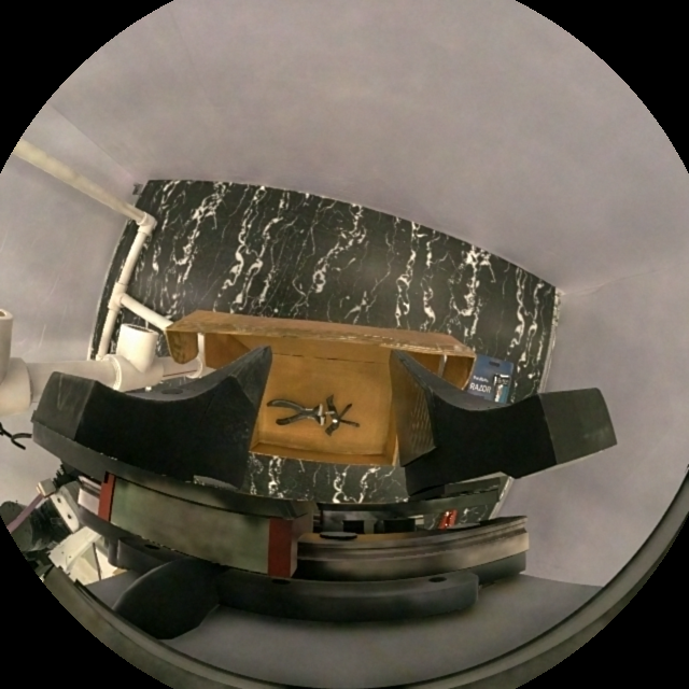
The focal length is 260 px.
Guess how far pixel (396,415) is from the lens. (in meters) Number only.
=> 0.131
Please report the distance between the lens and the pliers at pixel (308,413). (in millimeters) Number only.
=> 466
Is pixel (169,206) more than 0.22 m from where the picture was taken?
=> yes
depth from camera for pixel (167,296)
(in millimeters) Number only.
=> 484
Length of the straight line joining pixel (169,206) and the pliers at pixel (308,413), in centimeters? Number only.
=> 59.0
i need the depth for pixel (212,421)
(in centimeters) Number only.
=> 8.3
